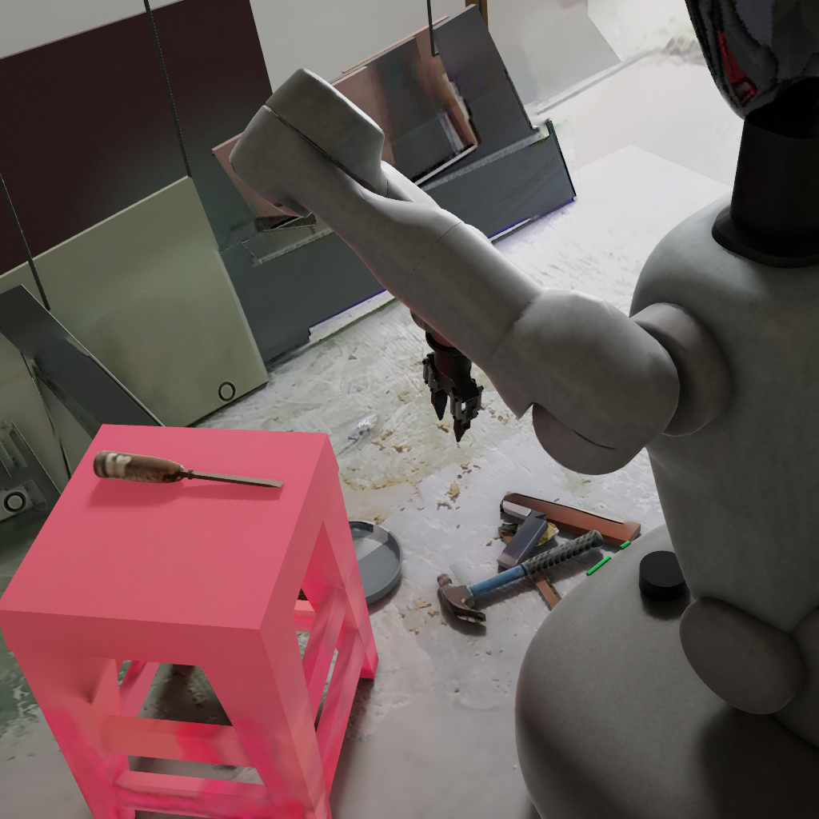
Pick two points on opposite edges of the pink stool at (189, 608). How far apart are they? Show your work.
Actual size: about 49.0 cm
Endpoints: (189, 428), (189, 815)
Apparent size = 815 - 428 = 387 px
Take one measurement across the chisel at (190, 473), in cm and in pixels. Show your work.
Actual size: about 23.0 cm
Endpoints: (93, 463), (282, 484)
Apparent size = sqrt((282 - 93)^2 + (484 - 463)^2) = 190 px
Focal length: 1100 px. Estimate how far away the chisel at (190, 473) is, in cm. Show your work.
Depth = focal length * actual size / apparent size = 1100 * 23.0 / 190 = 133.2 cm
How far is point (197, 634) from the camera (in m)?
1.155
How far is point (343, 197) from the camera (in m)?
0.923
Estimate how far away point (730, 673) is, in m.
1.162
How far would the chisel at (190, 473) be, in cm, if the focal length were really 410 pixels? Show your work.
Depth = focal length * actual size / apparent size = 410 * 23.0 / 190 = 49.6 cm
